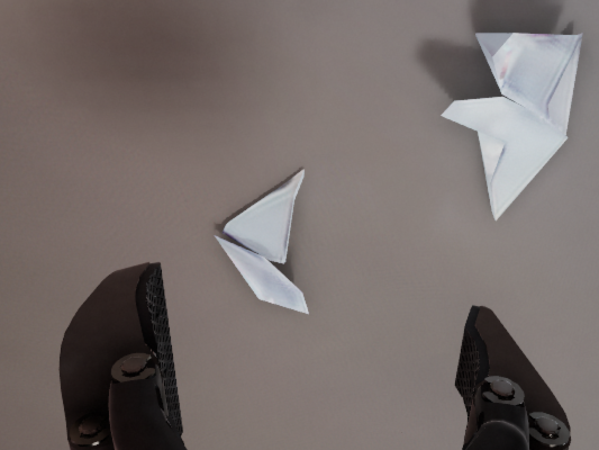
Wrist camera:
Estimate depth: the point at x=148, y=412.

9.7 centimeters

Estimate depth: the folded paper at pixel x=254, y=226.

27.4 centimeters

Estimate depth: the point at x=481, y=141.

25.8 centimeters

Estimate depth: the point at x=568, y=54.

22.9 centimeters

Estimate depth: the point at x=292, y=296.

27.2 centimeters

